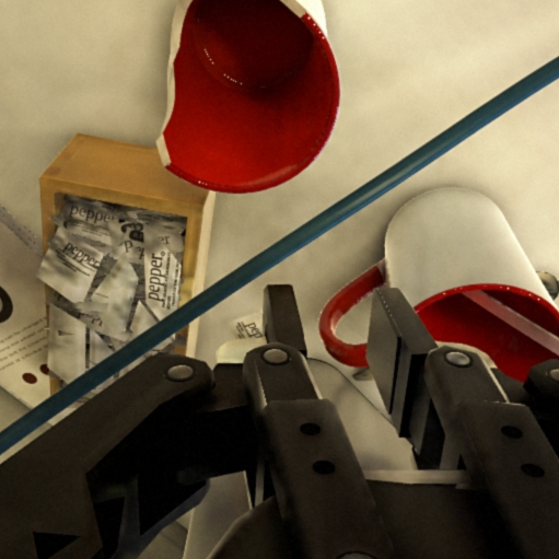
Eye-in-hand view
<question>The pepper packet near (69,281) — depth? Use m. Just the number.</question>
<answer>0.364</answer>
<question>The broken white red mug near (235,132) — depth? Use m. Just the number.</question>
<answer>0.320</answer>
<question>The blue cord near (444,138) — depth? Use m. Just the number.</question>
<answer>0.278</answer>
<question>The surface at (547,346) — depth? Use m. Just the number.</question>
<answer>0.323</answer>
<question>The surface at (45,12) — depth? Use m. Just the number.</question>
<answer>0.353</answer>
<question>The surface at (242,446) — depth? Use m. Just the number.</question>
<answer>0.121</answer>
